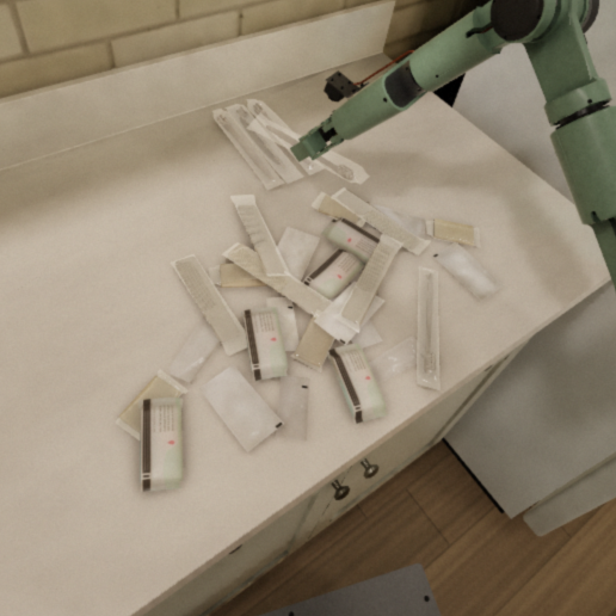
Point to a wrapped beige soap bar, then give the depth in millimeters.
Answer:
(128, 418), 584 millimeters

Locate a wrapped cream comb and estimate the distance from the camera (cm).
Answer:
(232, 331), 65.9 cm

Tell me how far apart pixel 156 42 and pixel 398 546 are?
4.171ft

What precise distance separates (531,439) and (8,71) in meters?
1.221

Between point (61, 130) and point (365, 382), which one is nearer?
point (365, 382)

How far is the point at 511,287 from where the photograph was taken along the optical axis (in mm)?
770

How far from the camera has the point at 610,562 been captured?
148.8 cm

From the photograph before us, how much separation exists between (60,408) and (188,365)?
0.459 ft

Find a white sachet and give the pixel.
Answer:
[238, 408]

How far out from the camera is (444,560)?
1.434 meters

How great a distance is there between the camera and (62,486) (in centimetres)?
54.5

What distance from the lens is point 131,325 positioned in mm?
655

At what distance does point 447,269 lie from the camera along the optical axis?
0.772m

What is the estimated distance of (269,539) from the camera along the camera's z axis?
37.54 inches

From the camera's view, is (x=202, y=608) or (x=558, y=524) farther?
(x=558, y=524)

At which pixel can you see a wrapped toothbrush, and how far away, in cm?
(338, 166), 74.1 cm

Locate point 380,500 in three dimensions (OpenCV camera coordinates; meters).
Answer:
(0.193, 0.514, 1.496)

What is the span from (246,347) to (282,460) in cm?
14.1

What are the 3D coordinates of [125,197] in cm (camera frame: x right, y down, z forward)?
(-25.6, -15.5, 76.8)

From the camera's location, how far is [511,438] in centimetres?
133.1

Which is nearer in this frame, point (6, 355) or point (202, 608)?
point (6, 355)
